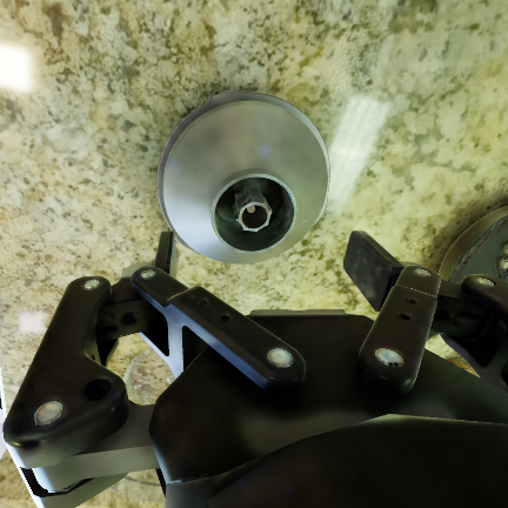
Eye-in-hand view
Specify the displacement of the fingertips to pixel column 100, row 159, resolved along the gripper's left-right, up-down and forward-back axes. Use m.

left: 0.115, up: 0.017, forward: 0.121

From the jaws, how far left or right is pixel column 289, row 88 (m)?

right: 0.039

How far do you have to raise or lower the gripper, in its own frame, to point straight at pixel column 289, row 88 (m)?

up: 0.070

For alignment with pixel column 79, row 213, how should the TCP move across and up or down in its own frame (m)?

left: 0.142, down: 0.032

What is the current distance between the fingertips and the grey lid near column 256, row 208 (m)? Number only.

0.061

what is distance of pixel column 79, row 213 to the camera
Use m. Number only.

0.289

